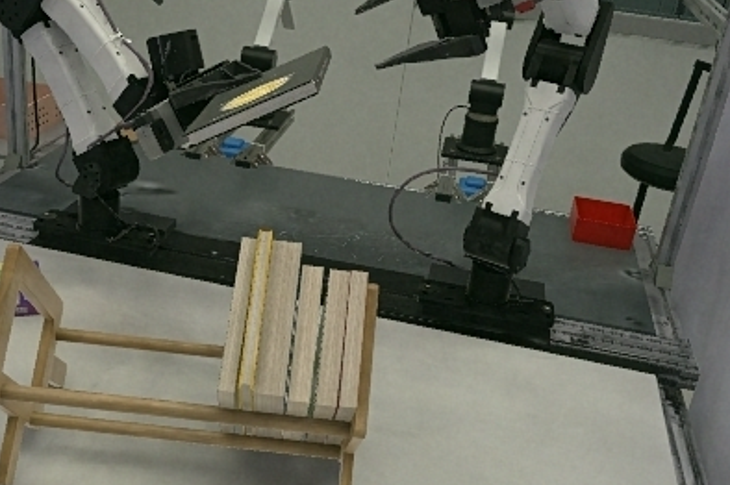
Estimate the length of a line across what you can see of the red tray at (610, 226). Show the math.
Real size ≈ 12.4 cm
Edges: (568, 217), (636, 229)
Apparent size = √((636 − 568)² + (229 − 217)²) = 69 px
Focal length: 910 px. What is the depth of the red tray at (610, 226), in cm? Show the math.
Depth = focal length × real size ÷ apparent size = 910 × 12.4 ÷ 69 = 163.5 cm
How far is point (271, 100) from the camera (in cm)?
94.0
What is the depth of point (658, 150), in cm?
264.6
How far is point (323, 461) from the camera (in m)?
1.01
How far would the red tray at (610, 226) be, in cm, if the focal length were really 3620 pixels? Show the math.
Depth = focal length × real size ÷ apparent size = 3620 × 12.4 ÷ 69 = 650.6 cm
